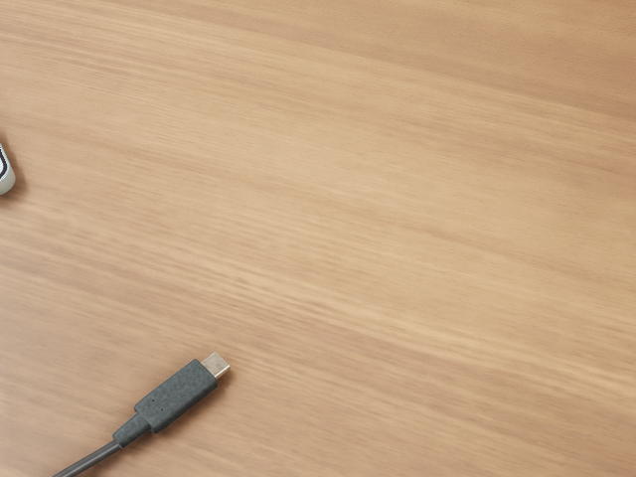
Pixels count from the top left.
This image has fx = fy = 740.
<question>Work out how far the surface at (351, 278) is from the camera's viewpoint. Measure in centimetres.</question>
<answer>26.9 centimeters.</answer>
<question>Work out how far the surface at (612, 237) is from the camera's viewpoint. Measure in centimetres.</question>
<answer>28.6 centimeters.</answer>
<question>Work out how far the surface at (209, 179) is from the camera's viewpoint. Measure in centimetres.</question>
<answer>30.0 centimeters.</answer>
